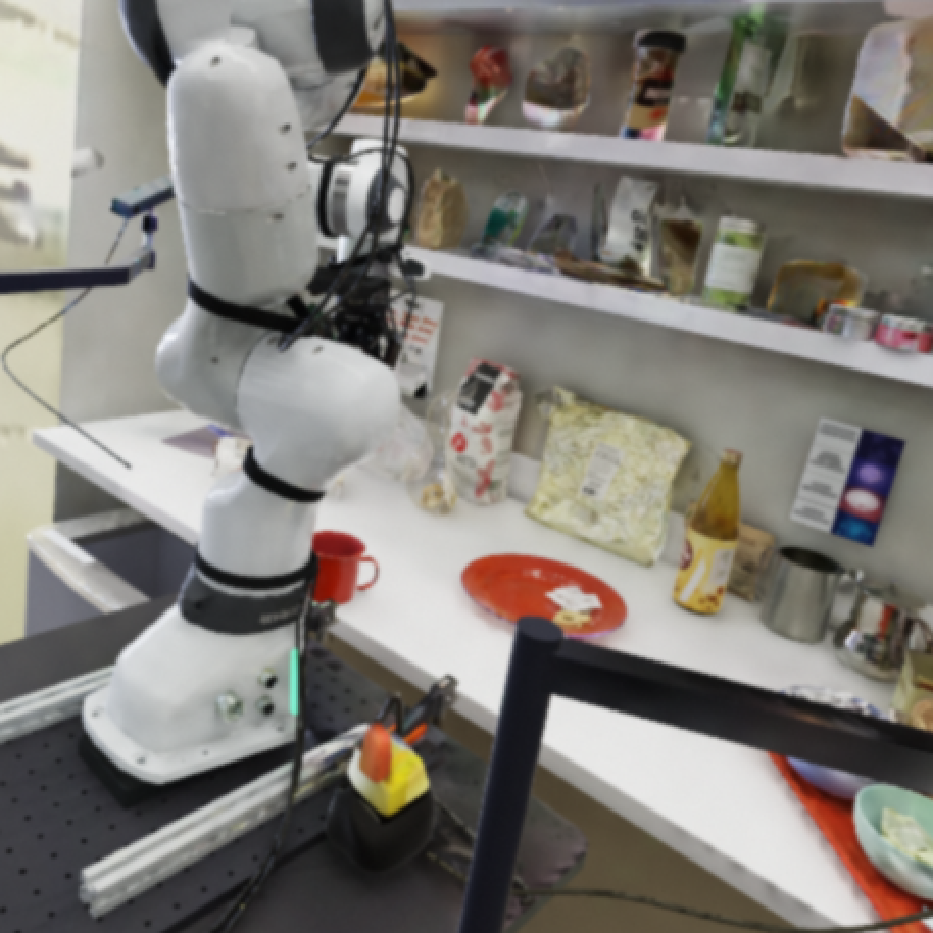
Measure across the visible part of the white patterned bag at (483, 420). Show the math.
Real size ≈ 28.6 cm
Edges: (471, 502), (493, 363)
Apparent size = √((493 − 471)² + (502 − 363)²) = 141 px
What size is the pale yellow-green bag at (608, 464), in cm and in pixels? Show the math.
Real size ≈ 25.3 cm
Edges: (582, 540), (627, 414)
Apparent size = √((627 − 582)² + (540 − 414)²) = 134 px
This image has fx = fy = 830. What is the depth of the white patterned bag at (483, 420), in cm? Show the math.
Depth = focal length × real size ÷ apparent size = 830 × 28.6 ÷ 141 = 168.4 cm
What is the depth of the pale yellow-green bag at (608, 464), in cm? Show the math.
Depth = focal length × real size ÷ apparent size = 830 × 25.3 ÷ 134 = 156.7 cm
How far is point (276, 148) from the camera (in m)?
0.629
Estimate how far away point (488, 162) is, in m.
1.745
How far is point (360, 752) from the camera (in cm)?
73.4
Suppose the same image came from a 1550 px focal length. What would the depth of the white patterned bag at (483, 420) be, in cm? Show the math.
Depth = focal length × real size ÷ apparent size = 1550 × 28.6 ÷ 141 = 314.4 cm
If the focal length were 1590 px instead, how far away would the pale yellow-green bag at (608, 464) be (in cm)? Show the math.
Depth = focal length × real size ÷ apparent size = 1590 × 25.3 ÷ 134 = 300.2 cm
